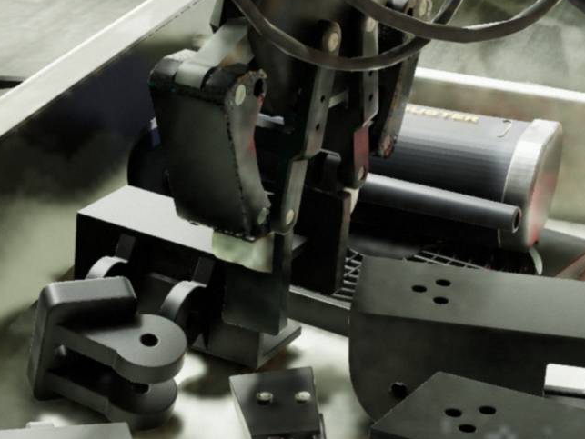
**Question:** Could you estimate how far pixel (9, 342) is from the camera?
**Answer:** It's 59.4 centimetres away.

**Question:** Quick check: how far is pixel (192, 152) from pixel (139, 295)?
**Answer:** It's about 9.9 centimetres.

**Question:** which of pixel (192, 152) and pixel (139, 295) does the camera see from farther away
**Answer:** I'd go with pixel (139, 295).

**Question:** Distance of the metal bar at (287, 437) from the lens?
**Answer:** The camera is 51.9 centimetres from the metal bar at (287, 437).

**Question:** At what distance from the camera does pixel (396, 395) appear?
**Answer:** 54.0 centimetres or so.

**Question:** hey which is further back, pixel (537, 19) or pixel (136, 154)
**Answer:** Farther: pixel (136, 154)

